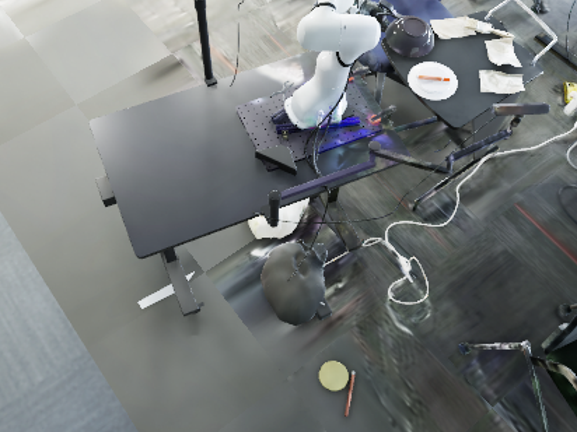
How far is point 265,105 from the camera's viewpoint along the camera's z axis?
6.965 feet

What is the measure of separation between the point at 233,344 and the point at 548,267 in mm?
1499

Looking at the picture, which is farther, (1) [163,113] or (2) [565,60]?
(2) [565,60]

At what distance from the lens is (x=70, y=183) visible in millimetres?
2818

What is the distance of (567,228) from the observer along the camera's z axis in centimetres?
281.1

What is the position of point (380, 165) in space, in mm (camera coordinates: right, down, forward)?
(320, -177, 2033)

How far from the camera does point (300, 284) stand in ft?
8.23

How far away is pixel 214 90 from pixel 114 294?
1047 mm

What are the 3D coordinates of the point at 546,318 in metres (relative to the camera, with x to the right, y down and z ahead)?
(1.148, 0.456, 2.589)

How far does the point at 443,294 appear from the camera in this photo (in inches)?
103.22

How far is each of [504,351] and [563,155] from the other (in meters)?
1.14

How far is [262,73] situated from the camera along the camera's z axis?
2212mm

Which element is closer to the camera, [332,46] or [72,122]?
[332,46]

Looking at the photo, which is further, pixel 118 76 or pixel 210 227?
pixel 118 76

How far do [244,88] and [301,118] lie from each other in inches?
11.48

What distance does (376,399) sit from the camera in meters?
2.38

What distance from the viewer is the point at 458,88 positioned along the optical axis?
2265mm
